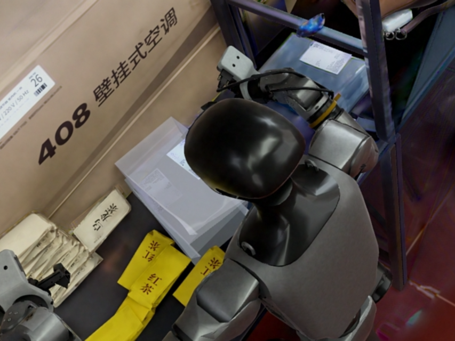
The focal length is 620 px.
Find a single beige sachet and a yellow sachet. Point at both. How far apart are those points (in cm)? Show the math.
Single beige sachet: at (117, 209), depth: about 126.8 cm
Yellow sachet: at (151, 284), depth: about 115.9 cm
Offset across the image: about 16.0 cm
Depth offset = 126.8 - 115.9 = 10.9 cm
Total distance = sqrt(offset across the image^2 + depth offset^2) = sqrt(16.0^2 + 10.9^2) = 19.4 cm
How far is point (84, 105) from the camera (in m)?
1.113
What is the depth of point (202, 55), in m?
1.338
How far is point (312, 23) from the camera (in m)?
1.136
